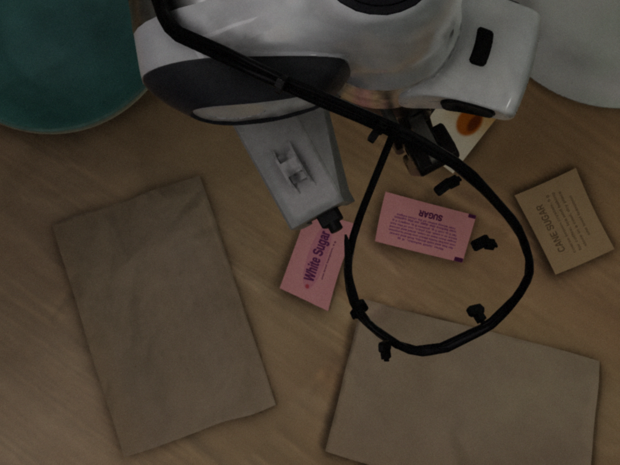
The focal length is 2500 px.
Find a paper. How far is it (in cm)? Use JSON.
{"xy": [170, 366], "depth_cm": 166.9}
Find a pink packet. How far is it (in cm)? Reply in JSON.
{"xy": [418, 230], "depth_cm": 167.6}
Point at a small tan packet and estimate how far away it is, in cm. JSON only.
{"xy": [569, 207], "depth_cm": 167.3}
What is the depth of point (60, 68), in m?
1.710
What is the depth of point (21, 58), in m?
1.713
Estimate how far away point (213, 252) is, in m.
1.681
